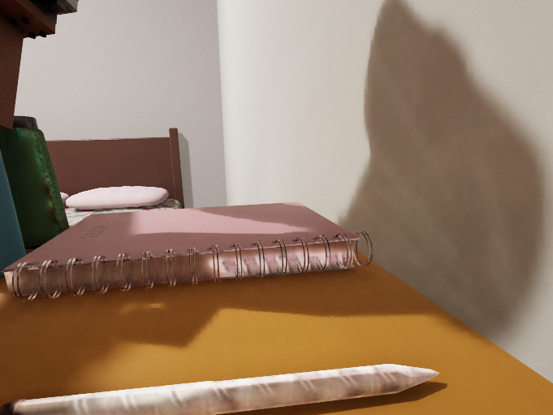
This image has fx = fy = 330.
est. distance the white pen at 386,375 to point 107,255: 15.7 centimetres
camera depth of point 83,291: 16.9 centimetres
depth at point 108,261: 17.0 centimetres
estimated 3D distance, point 83,291 to point 309,235: 13.9 centimetres
farther of the pink spiral notebook at 135,258 and the white pen at 386,375: the pink spiral notebook
